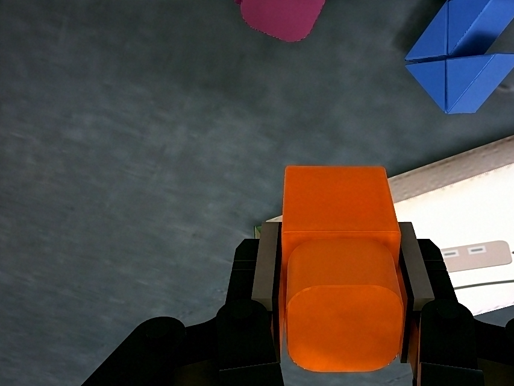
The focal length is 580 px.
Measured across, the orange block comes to 3 cm.
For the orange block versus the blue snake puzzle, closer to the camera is the orange block.
